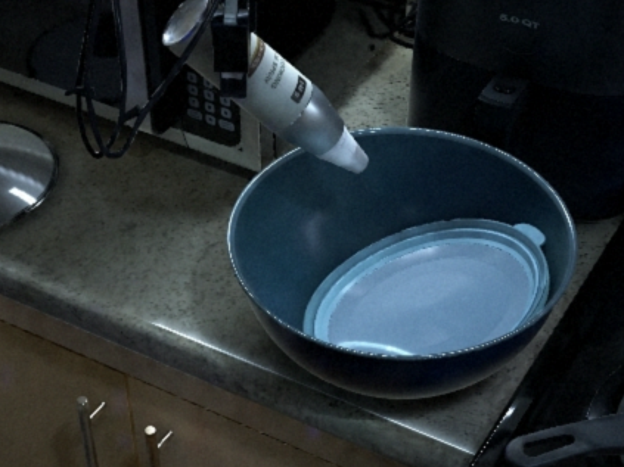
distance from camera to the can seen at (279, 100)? 1.16 meters
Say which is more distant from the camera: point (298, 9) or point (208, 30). Point (298, 9)
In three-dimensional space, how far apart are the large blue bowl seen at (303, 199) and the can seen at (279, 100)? 0.19 meters
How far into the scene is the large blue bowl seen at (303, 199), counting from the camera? 1.33 meters
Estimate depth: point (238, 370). 1.28 meters
